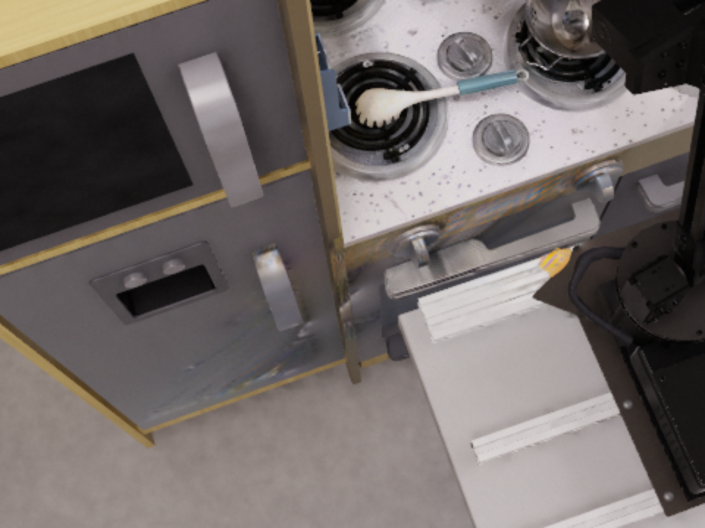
Operator: From where the camera sits, does the panel knob at (x=598, y=179) lie nearer than the surface at (x=295, y=342)? Return JSON.
Robot: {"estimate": true}
Operator: Guess how far the gray door at (x=125, y=311) is from the lens. Use m. Return JSON.
Robot: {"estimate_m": 1.052}
Operator: How much distance separates the camera from the surface at (x=184, y=122) in m? Return JSON.
Robot: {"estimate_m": 0.762}
Operator: What depth would a depth sensor at the camera report for the white pasta spoon at (x=385, y=106) in m? Return JSON.
Robot: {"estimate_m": 1.056}
